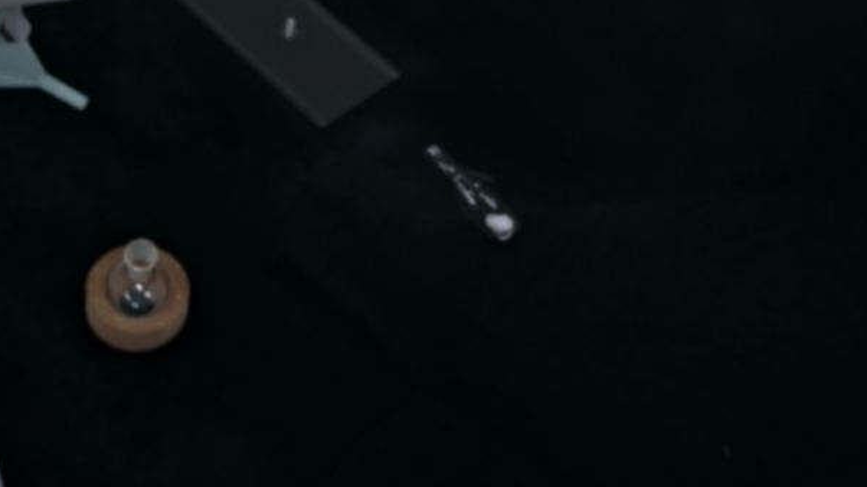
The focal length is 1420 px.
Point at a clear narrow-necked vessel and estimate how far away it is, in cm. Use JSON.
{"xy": [497, 218], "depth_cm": 118.8}
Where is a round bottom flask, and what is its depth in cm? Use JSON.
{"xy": [131, 294], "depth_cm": 106.7}
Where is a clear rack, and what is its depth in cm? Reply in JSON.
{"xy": [303, 55], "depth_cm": 128.5}
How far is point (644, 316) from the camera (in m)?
1.16
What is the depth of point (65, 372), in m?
1.08
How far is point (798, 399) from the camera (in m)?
1.12
